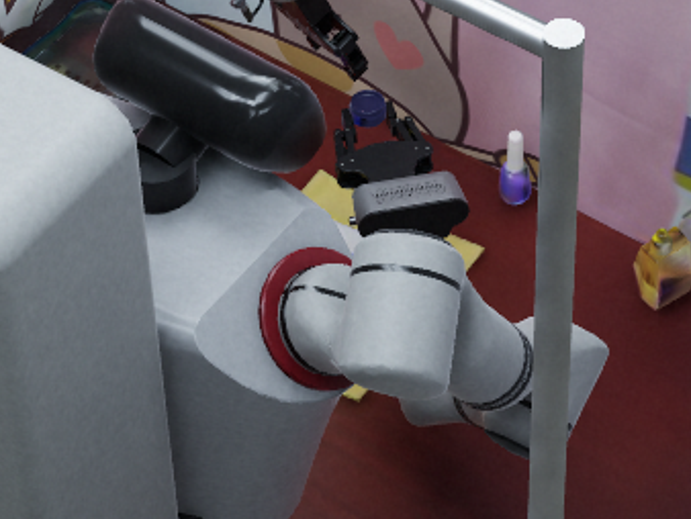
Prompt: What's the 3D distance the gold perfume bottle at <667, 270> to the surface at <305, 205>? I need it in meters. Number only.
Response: 0.7

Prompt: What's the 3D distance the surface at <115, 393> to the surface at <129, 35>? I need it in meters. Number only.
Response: 0.3

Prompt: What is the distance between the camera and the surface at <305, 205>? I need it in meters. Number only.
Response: 2.3

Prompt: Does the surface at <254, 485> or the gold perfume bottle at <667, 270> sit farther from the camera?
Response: gold perfume bottle at <667, 270>

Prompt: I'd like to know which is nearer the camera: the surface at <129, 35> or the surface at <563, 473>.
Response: surface at <563, 473>

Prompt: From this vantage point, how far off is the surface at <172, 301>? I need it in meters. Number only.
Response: 2.3

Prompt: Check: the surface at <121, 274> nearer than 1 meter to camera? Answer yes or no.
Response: No.

